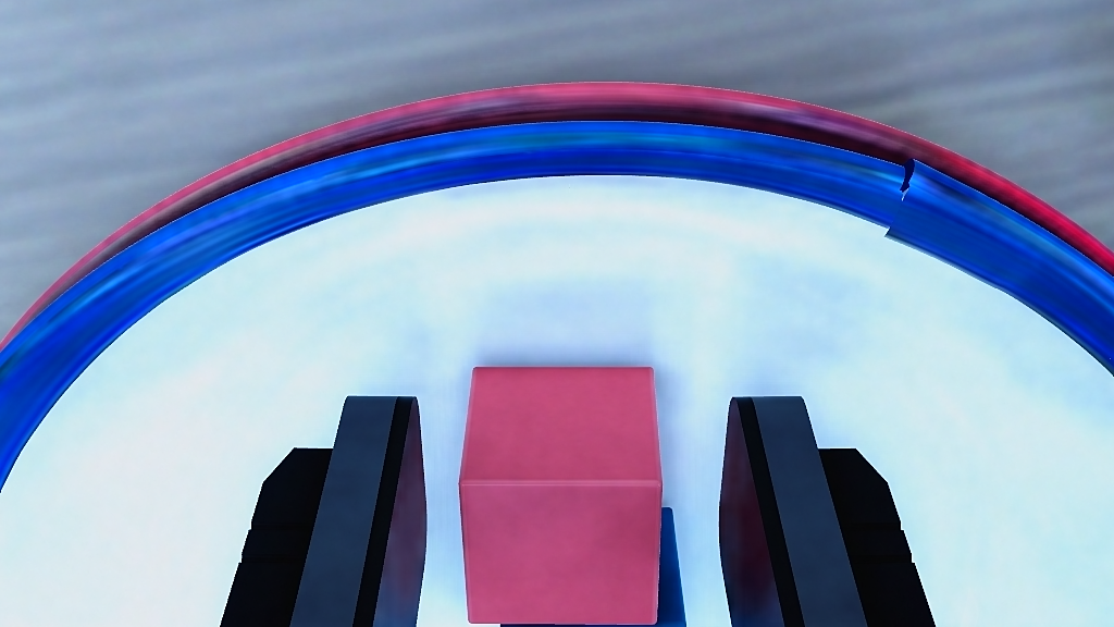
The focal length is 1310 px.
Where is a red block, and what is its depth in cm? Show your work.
Location: (579, 439)
Edge pixels: (560, 367), (560, 623)
Size in pixels = 623 - 367 = 256 px
Actual size ≈ 2.8 cm
Distance = focal length · actual size / size in pixels = 1310 · 2.8 / 256 = 14.3 cm
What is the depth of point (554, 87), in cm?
10.6
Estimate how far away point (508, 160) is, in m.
0.102
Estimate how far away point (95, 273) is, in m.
0.106
